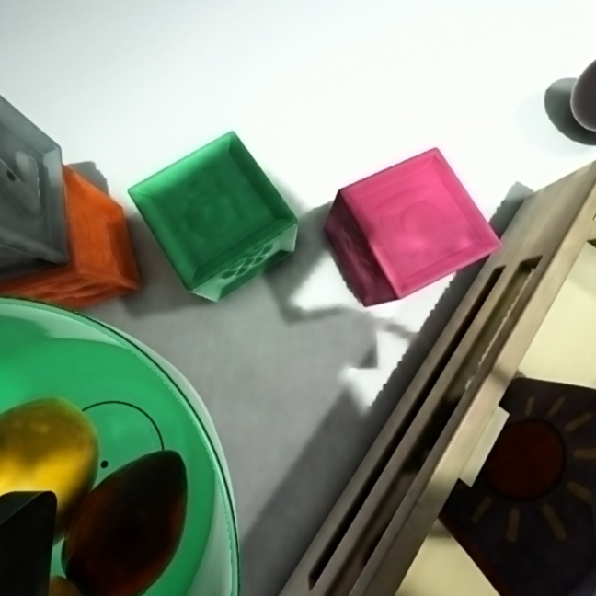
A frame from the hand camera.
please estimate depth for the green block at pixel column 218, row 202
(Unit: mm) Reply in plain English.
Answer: 132 mm from the camera.
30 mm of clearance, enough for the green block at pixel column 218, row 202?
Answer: no
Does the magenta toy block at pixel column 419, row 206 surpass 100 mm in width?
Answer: no
